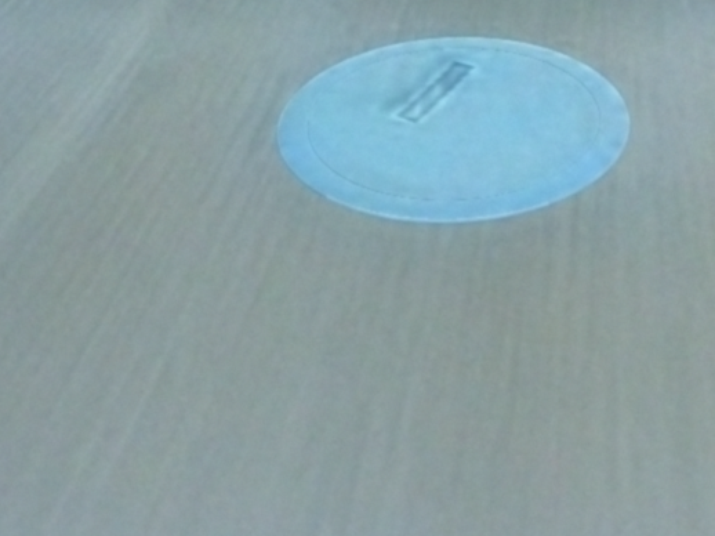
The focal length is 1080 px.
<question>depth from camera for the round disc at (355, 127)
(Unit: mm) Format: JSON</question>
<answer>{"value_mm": 226}</answer>
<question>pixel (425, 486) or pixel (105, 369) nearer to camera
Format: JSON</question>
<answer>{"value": "pixel (425, 486)"}</answer>
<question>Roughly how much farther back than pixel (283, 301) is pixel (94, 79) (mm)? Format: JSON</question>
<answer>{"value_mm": 67}</answer>
